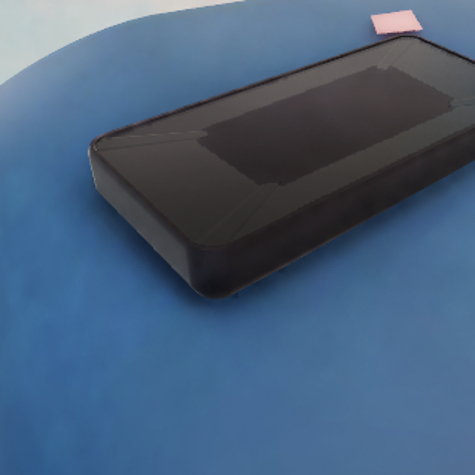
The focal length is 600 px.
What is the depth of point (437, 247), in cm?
19.7
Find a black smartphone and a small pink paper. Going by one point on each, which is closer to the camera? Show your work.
Black smartphone: at (352, 149), depth ≈ 20.8 cm
Small pink paper: at (405, 23), depth ≈ 30.4 cm
Compare the depths: 20.8 < 30.4
Closer: black smartphone
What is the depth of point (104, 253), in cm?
19.5
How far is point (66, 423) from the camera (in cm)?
15.5
